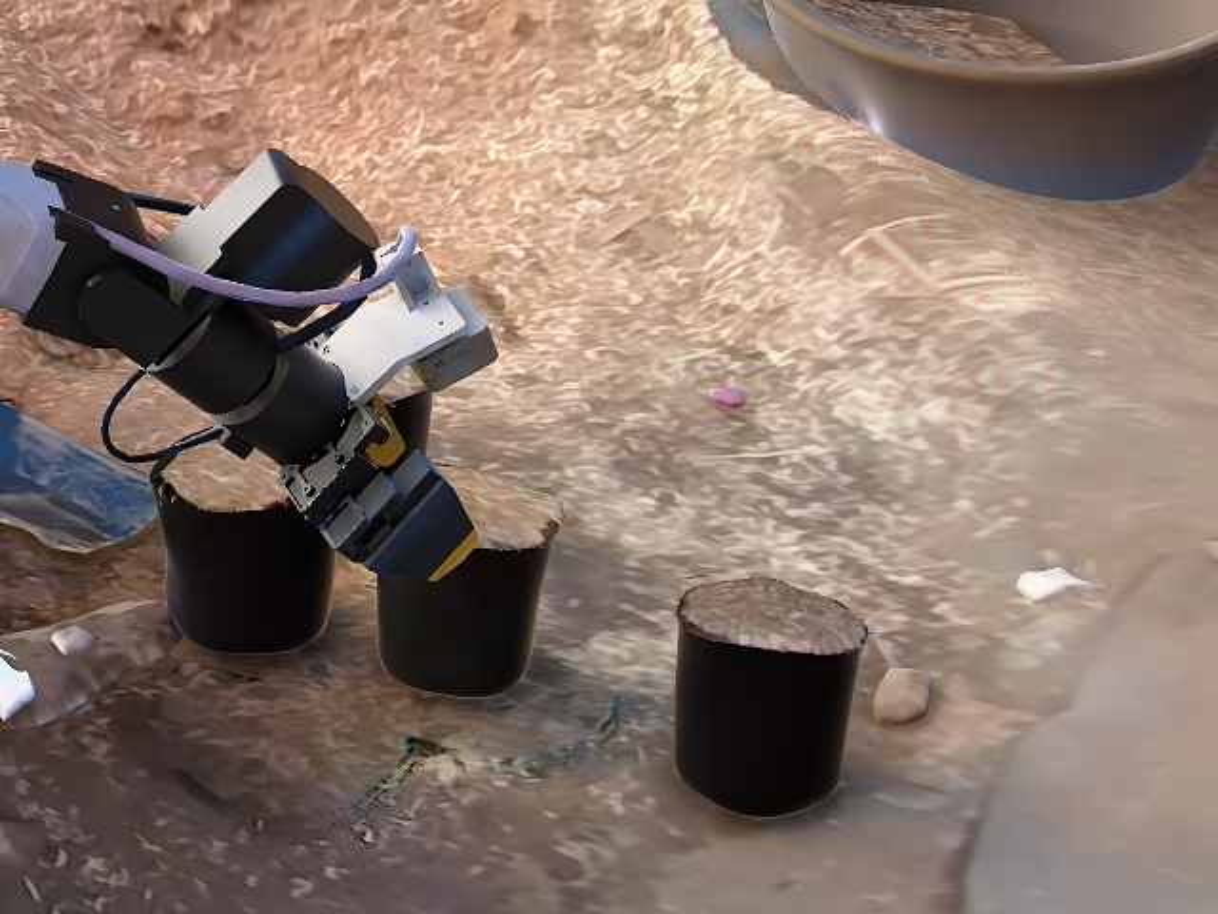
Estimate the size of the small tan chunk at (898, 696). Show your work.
True size: about 3.1 cm
Edge pixels: (874, 696), (930, 696)
Size in the image = 930 - 874 = 56 px
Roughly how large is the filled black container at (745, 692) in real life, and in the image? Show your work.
True size: about 12.4 cm
Edge pixels: (728, 811), (782, 582)
Size in the image = sqrt((782 - 728)^2 + (811 - 582)^2) = 235 px
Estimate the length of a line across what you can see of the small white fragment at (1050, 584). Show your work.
True size: about 3.6 cm
Edge pixels: (1018, 589), (1081, 580)
Size in the image = sqrt((1081 - 1018)^2 + (589 - 580)^2) = 64 px
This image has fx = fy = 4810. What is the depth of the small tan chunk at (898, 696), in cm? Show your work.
Depth = focal length * true size / size in the image = 4810 * 3.1 / 56 = 266.3 cm
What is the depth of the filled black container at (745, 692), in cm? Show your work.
Depth = focal length * true size / size in the image = 4810 * 12.4 / 235 = 253.8 cm
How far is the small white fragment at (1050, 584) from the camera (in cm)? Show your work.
Depth = focal length * true size / size in the image = 4810 * 3.6 / 64 = 270.6 cm
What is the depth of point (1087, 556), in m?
2.734
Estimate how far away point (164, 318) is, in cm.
233.8
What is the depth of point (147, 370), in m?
2.377
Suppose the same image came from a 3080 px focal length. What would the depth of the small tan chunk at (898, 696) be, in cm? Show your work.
Depth = focal length * true size / size in the image = 3080 * 3.1 / 56 = 170.5 cm
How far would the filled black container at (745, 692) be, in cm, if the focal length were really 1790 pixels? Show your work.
Depth = focal length * true size / size in the image = 1790 * 12.4 / 235 = 94.5 cm
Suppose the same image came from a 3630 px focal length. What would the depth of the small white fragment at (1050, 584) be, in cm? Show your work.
Depth = focal length * true size / size in the image = 3630 * 3.6 / 64 = 204.2 cm
